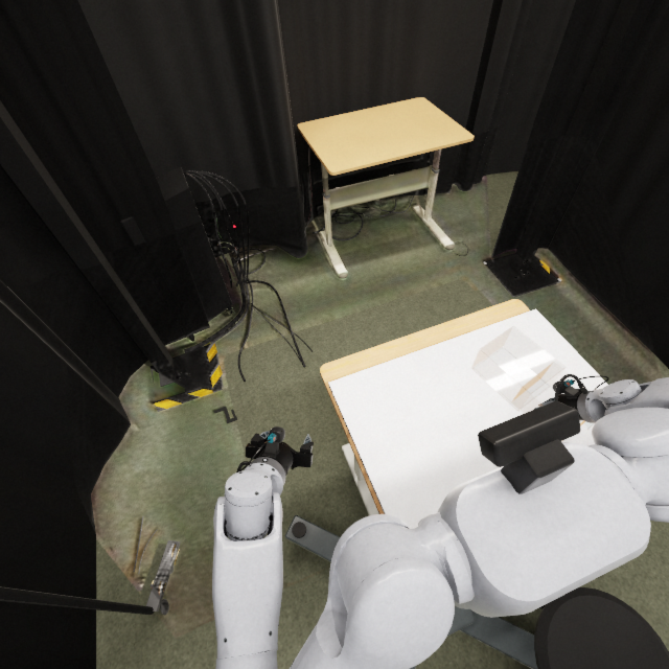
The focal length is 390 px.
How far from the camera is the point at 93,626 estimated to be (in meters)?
1.421

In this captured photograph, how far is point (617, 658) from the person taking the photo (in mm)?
980

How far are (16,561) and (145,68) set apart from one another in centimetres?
202.6

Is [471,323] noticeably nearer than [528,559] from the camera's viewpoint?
No

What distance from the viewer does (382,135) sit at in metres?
2.186

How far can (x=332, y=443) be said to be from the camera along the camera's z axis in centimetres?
184.7

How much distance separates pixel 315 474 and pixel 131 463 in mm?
874

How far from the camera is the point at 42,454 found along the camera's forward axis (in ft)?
4.738

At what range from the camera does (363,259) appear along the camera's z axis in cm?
262.5

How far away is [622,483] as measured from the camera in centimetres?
45.4

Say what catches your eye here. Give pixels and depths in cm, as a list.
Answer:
- clear plastic box (512,365): 113.5 cm

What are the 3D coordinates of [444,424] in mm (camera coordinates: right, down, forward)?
(326, 268, 1149)

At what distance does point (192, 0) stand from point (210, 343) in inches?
63.47

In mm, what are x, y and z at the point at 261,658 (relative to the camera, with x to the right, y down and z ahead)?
(-96, 429, 515)

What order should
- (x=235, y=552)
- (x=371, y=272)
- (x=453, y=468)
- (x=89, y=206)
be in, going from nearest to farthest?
(x=235, y=552) < (x=453, y=468) < (x=89, y=206) < (x=371, y=272)

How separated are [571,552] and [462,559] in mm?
112

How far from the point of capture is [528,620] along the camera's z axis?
1407 mm

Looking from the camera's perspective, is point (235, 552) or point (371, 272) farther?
point (371, 272)
